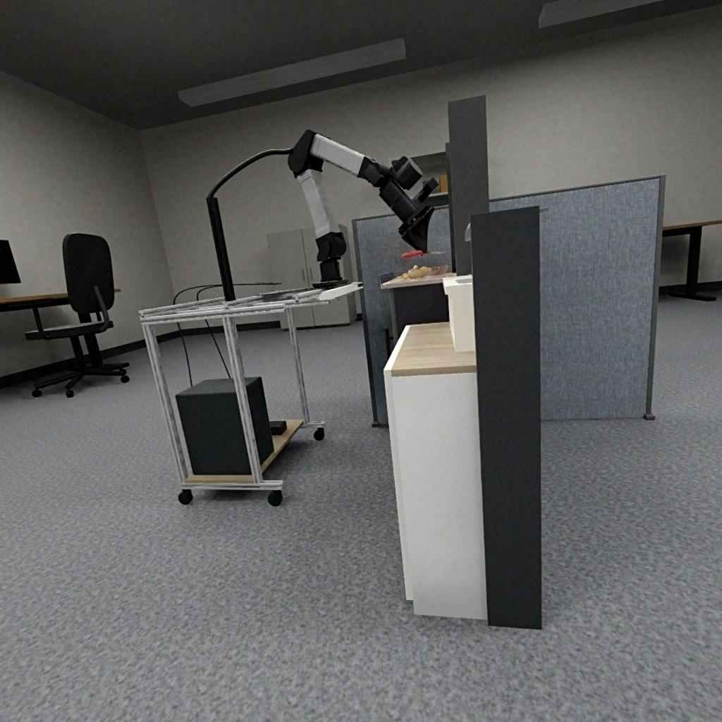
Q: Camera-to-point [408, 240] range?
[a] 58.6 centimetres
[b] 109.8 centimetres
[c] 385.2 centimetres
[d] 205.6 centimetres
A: [b] 109.8 centimetres
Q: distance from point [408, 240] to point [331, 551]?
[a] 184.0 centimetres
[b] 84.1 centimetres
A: [b] 84.1 centimetres
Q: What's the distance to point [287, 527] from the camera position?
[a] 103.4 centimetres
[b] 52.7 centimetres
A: [a] 103.4 centimetres
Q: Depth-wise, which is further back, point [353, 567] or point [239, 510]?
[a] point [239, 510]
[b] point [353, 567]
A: [a] point [239, 510]
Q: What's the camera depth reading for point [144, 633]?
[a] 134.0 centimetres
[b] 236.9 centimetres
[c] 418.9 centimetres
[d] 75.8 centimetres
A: [d] 75.8 centimetres
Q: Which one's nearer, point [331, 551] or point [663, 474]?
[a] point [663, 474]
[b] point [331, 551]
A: [b] point [331, 551]
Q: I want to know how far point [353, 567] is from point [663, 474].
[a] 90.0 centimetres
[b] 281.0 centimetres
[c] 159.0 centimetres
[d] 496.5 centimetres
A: [a] 90.0 centimetres
